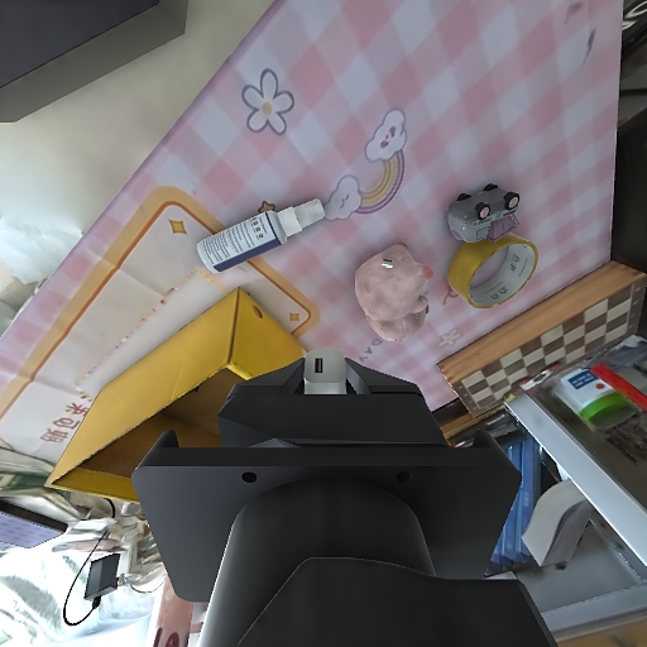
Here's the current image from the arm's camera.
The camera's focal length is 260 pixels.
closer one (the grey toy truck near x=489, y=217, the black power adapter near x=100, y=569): The grey toy truck.
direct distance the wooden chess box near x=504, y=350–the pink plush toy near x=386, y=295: 10.2 in.
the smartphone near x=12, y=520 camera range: 14.7 in.
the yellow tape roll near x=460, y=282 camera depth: 12.0 in.
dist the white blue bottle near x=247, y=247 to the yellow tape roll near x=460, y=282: 9.5 in.
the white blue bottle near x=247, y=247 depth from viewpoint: 9.0 in.
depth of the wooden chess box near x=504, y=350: 15.2 in.
